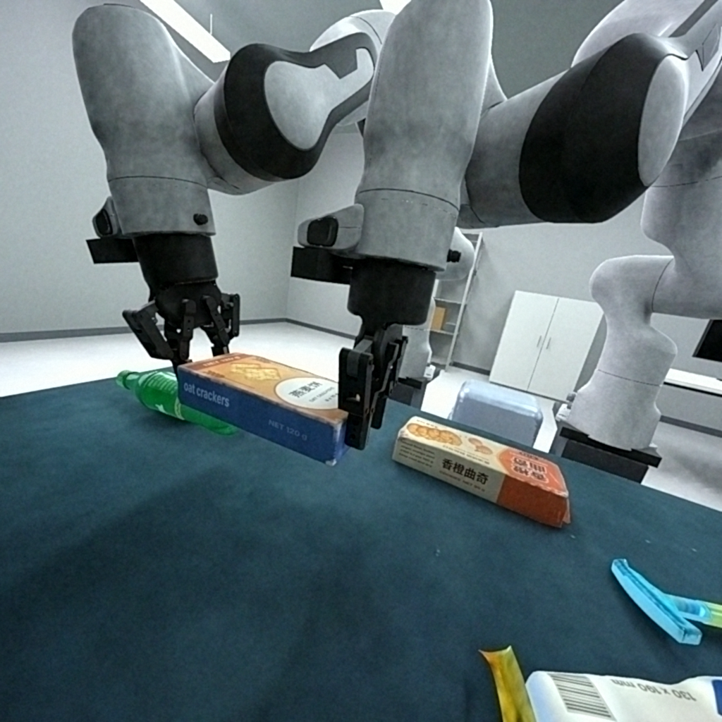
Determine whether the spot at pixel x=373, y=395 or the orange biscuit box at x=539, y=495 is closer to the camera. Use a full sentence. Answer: In the comparison between the spot at pixel x=373, y=395 and the orange biscuit box at x=539, y=495, the closer to the camera is the spot at pixel x=373, y=395.
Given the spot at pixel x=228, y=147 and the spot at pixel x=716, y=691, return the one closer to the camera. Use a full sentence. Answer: Of the spot at pixel x=228, y=147 and the spot at pixel x=716, y=691, the lower depth value goes to the spot at pixel x=716, y=691.
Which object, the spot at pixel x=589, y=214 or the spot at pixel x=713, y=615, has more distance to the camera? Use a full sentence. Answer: Comparing how far the spot at pixel x=589, y=214 and the spot at pixel x=713, y=615 are from the camera, the farther is the spot at pixel x=713, y=615.
